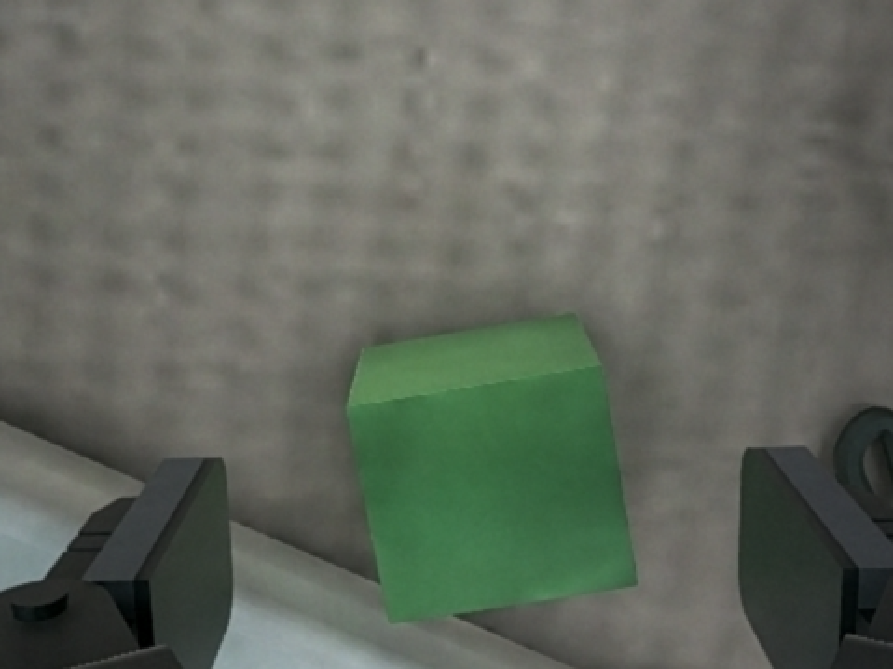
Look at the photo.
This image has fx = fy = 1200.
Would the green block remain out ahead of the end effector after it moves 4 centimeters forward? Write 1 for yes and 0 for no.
0
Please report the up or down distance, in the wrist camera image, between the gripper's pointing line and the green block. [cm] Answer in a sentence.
Offset is 0.7 centimeters up.
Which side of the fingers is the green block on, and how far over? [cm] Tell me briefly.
Estimate: 0.3 centimeters right.
